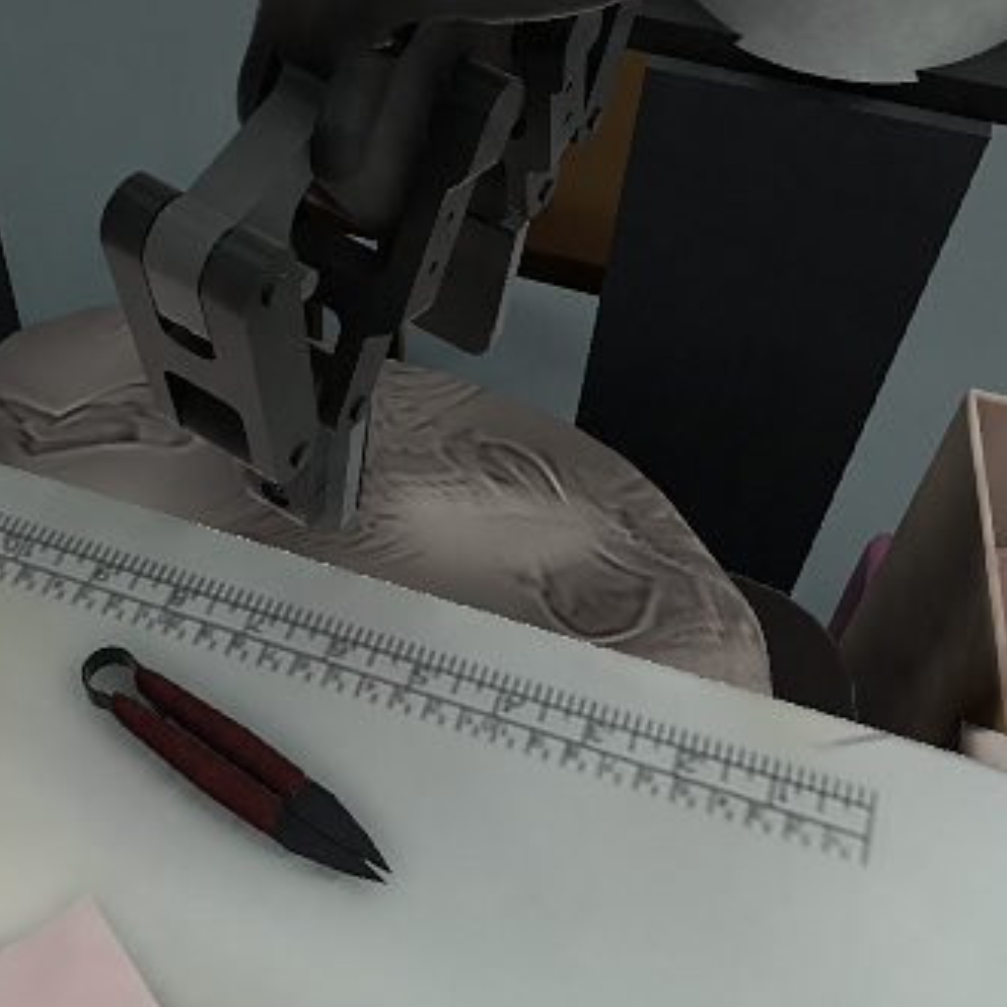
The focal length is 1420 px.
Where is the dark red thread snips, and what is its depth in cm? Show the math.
Position in the image: (247, 783)
Edge pixels: (85, 663), (387, 872)
Size in pixels = sqrt((387 - 85)**2 + (872 - 663)**2) = 367 px
True size ~ 10.5 cm
Depth = focal length * true size / size in pixels = 1420 * 10.5 / 367 = 40.6 cm
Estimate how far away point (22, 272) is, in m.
1.636
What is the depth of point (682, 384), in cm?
73.1
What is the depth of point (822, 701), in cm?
65.5
